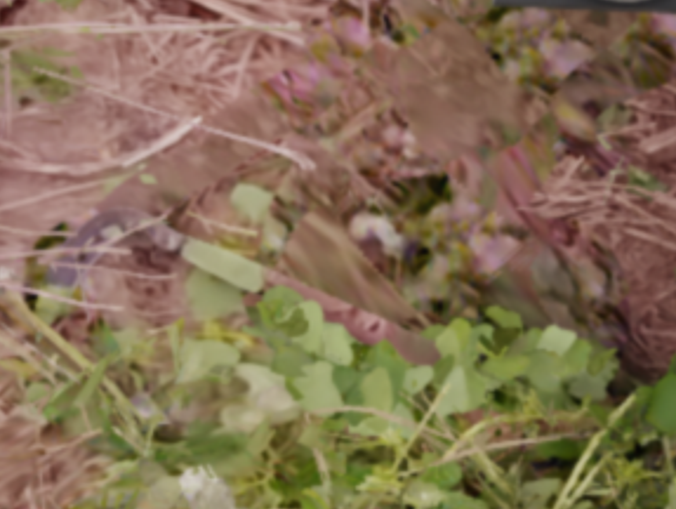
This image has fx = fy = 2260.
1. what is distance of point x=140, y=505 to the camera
Approx. 2.09 m
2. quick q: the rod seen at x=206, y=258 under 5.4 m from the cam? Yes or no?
Yes
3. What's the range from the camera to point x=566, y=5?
Approx. 2.21 m
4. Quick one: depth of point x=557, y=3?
Approx. 2.21 m
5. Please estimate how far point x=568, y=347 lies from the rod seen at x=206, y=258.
Approx. 0.37 m
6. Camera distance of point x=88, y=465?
Approx. 2.15 m
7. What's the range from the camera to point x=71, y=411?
Approx. 2.14 m
